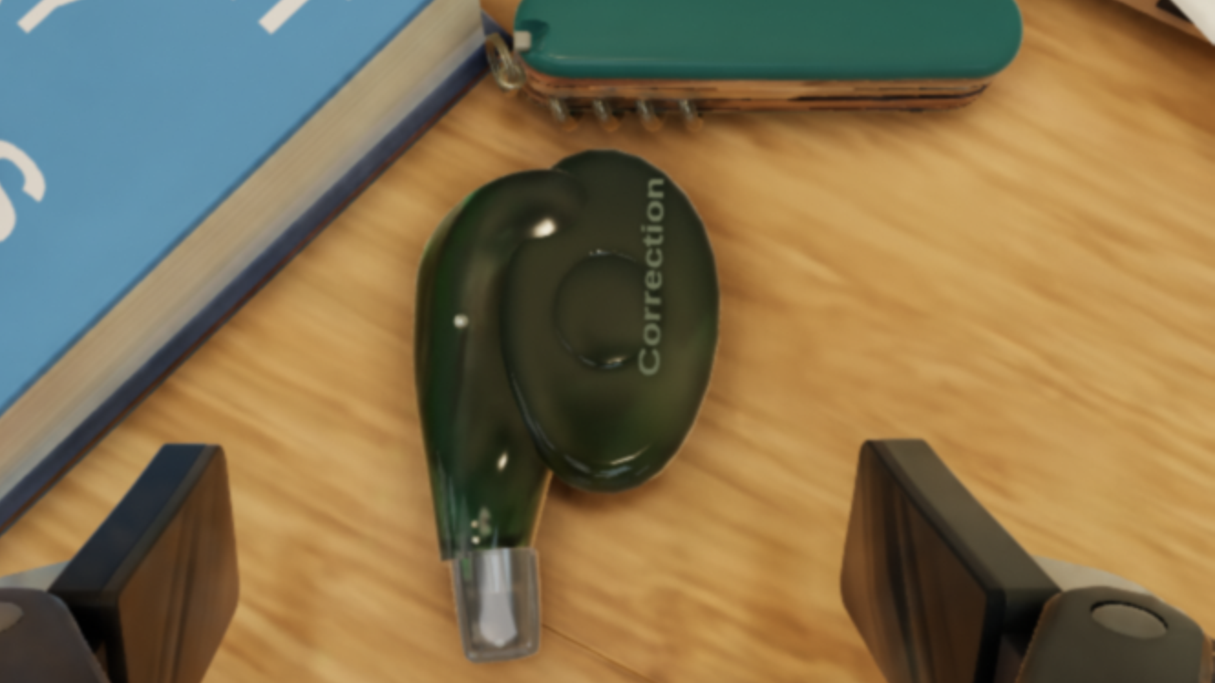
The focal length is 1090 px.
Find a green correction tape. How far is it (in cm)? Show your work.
Position in the image: (549, 344)
Edges: (541, 168), (590, 492)
Size in pixels = √((590 - 541)² + (492 - 168)²) = 328 px
Actual size ≈ 5.5 cm
Depth = focal length · actual size / size in pixels = 1090 · 5.5 / 328 = 18.3 cm
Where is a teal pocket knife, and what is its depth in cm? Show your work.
Position in the image: (779, 41)
Edges: (486, 53), (1017, 53)
Size in pixels = 1017 - 486 = 531 px
Actual size ≈ 9.1 cm
Depth = focal length · actual size / size in pixels = 1090 · 9.1 / 531 = 18.7 cm
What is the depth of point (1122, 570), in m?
0.192
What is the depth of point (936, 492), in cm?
11.0
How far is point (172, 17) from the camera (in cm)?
16.8
